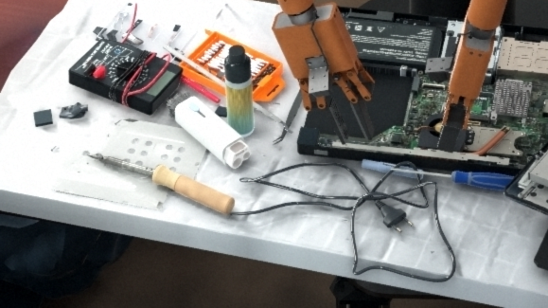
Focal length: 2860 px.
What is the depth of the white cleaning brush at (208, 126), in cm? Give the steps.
True span ~ 4.3 cm
Opposite edges: (197, 140), (218, 116)
Span in the image = sqrt((218 - 197)**2 + (140 - 116)**2) = 32 px
Depth = focal length * true span / span in the image = 2860 * 4.3 / 32 = 384.3 cm
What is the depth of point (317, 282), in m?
4.630
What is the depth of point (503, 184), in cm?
374.3
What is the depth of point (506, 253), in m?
3.677
